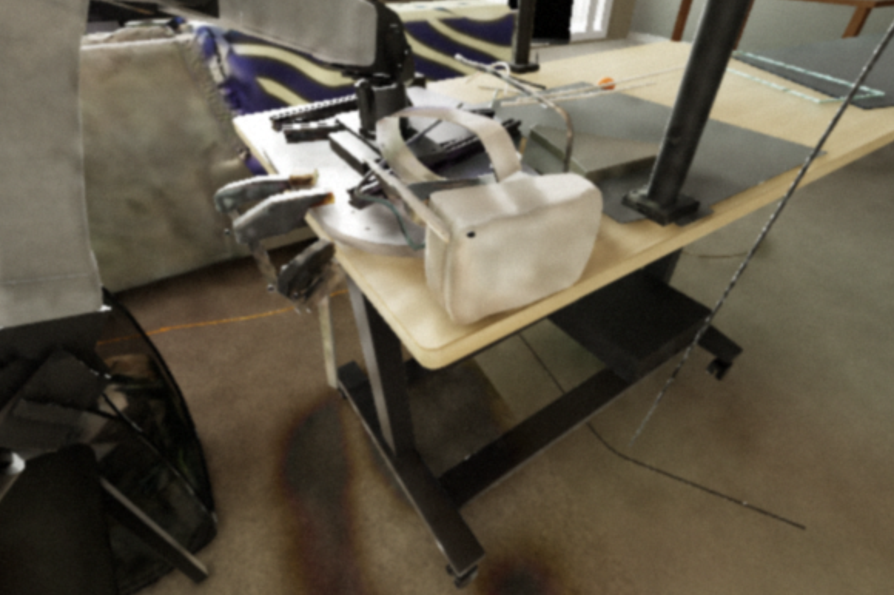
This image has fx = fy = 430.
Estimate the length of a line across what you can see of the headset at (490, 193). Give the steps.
Actual span ≈ 18.5 cm
Opposite edges: (445, 106), (544, 297)
Span in the image = √((544 − 445)² + (297 − 106)²) = 215 px
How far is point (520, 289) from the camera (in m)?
0.334
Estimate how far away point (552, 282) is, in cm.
35.0
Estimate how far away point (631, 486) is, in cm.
100.6
